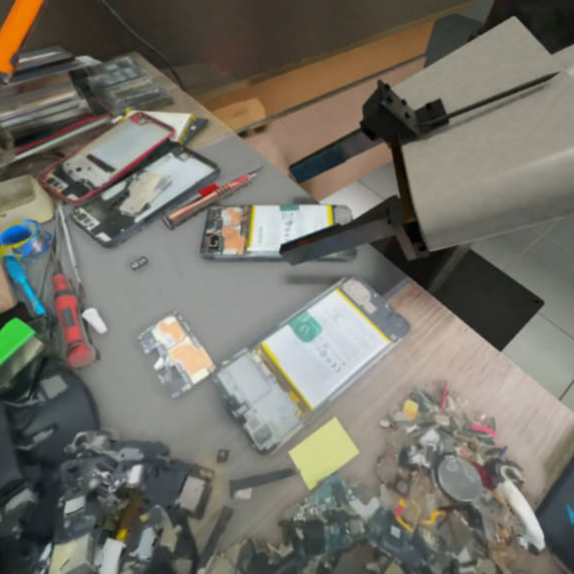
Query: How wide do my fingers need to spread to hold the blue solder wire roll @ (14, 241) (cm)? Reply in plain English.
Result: It's about 4.0 cm across.
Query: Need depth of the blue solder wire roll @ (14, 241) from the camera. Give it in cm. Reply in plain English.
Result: Around 29.4 cm.
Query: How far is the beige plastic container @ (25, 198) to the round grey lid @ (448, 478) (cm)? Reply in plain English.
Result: ~47.4 cm
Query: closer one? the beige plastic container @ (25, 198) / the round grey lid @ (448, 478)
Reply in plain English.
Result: The round grey lid is closest.
